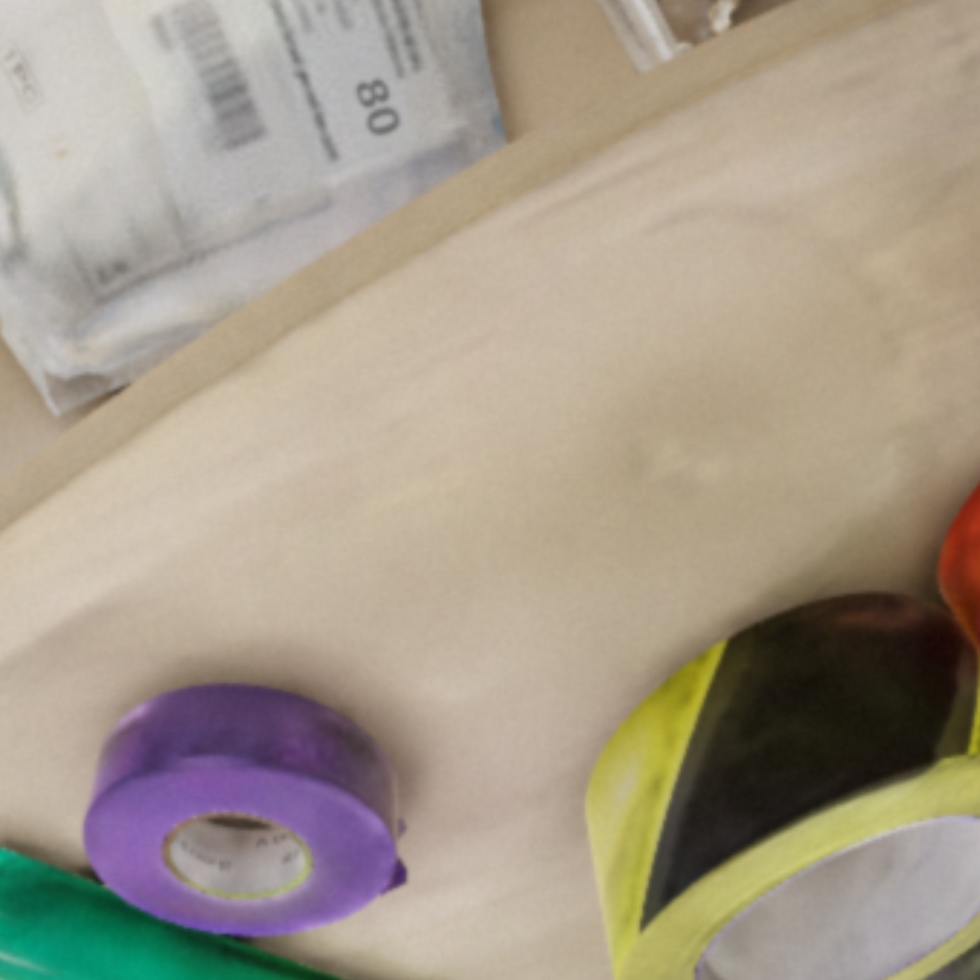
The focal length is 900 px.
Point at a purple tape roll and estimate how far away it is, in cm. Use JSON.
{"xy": [223, 727], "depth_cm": 17.5}
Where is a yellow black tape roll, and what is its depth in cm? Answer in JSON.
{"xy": [877, 722], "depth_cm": 14.8}
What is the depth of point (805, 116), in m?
0.120
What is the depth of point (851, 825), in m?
0.145
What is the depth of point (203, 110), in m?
0.240
